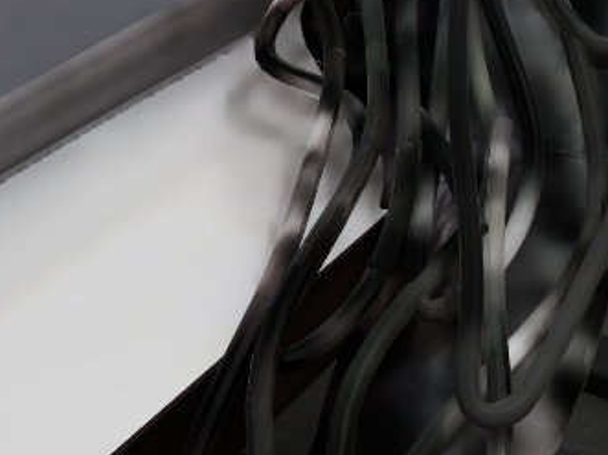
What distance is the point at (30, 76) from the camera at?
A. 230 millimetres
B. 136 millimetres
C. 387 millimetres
C. 387 millimetres
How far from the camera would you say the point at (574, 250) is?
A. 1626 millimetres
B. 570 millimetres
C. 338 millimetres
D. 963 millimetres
C. 338 millimetres
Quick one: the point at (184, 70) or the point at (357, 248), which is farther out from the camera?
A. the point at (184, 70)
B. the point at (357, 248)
A. the point at (184, 70)
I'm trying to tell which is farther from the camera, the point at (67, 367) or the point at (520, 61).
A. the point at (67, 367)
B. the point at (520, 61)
B. the point at (520, 61)
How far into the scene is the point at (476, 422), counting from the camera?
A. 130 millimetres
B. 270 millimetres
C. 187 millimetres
B. 270 millimetres
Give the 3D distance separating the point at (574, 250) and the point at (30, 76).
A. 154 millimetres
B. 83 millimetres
A. 154 millimetres
